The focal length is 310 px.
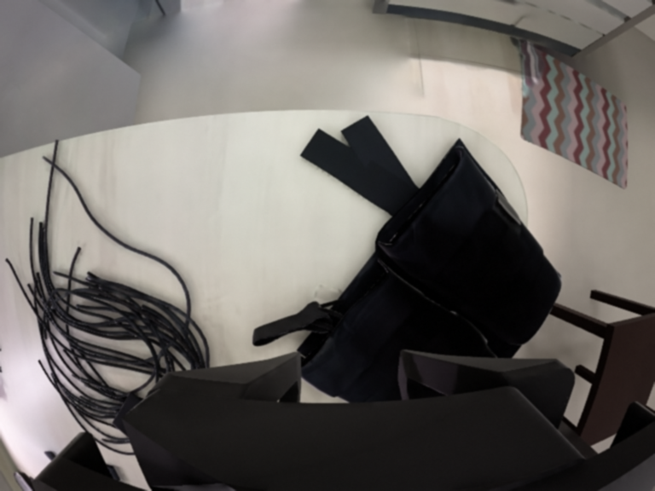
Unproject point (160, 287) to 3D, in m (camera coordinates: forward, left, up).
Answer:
(0.231, 0.139, -0.035)

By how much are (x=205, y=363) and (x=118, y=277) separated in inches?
4.26

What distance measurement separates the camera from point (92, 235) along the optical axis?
0.228 meters

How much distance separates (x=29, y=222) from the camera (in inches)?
8.93

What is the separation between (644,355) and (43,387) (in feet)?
4.555

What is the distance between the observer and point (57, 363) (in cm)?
24.0

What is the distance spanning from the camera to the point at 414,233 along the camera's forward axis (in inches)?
7.58

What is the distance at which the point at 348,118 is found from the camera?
22.0 cm

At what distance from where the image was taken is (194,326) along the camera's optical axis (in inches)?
9.02

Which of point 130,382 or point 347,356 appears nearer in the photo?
point 347,356

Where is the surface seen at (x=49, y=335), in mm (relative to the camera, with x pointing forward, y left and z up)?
(237, 311, -101)

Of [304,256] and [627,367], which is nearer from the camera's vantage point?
[304,256]

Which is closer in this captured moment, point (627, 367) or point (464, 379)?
point (464, 379)

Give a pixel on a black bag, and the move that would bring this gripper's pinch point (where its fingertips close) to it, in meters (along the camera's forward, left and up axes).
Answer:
(471,245), offset (0.073, -0.088, 0.050)

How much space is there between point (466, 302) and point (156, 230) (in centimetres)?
24.7

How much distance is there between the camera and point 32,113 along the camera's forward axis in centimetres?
47.2

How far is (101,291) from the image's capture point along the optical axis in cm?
22.1

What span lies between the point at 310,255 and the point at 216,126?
12.6cm
